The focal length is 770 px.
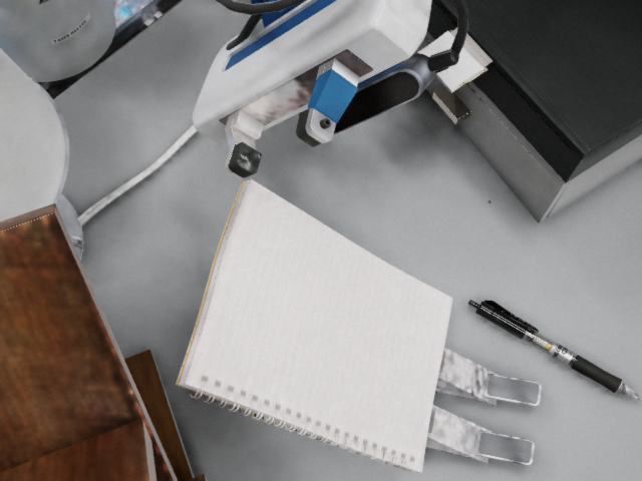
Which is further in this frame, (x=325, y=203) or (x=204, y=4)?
(x=204, y=4)

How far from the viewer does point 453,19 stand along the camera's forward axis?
610mm

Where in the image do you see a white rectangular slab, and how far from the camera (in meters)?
(291, 302), 0.476 meters

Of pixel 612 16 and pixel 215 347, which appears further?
pixel 612 16

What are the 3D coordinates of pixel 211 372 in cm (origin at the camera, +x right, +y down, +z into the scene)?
(-6.2, 7.4, 43.2)

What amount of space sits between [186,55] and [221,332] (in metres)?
0.380

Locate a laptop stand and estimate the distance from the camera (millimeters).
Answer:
(444, 432), 554 millimeters

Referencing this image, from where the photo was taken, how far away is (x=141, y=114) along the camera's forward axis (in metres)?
0.707

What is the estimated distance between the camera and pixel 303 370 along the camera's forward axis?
0.472 metres

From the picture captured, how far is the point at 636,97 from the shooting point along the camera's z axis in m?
0.576

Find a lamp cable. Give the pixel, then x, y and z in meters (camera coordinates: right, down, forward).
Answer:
(90,211), at (-0.197, -0.024, 0.656)

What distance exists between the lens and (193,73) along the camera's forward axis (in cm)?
72.6

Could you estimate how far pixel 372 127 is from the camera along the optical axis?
2.302ft

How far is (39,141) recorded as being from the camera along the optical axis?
1.612 feet

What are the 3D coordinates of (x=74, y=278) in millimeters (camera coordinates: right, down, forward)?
(-111, 17, 347)

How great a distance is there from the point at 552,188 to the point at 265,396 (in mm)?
304

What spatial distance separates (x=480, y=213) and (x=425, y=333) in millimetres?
164

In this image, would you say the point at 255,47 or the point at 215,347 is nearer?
the point at 215,347

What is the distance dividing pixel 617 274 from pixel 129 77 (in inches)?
18.60

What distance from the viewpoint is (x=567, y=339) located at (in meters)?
0.619
